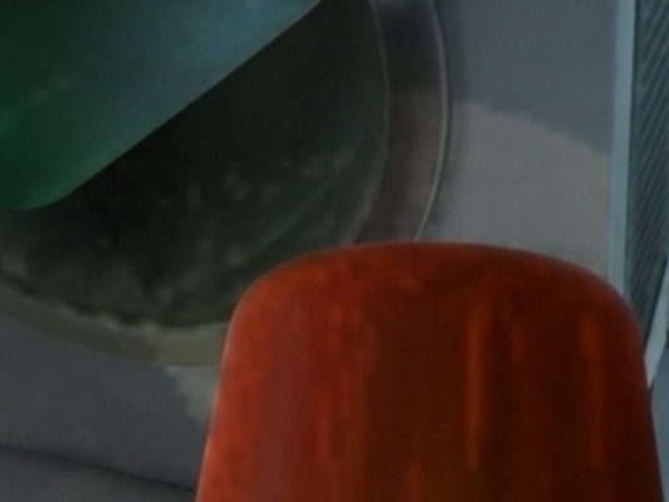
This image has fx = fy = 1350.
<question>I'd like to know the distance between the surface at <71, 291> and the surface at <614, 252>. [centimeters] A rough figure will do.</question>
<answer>13 cm</answer>
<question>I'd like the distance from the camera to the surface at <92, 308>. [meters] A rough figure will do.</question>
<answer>0.31 m</answer>
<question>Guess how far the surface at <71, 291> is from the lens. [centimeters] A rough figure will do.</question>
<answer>31 cm</answer>
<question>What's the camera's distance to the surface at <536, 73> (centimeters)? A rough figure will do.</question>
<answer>23 cm</answer>
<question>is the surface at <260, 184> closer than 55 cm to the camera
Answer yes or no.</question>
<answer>yes</answer>
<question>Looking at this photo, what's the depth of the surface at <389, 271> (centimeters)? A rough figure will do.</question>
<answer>17 cm</answer>
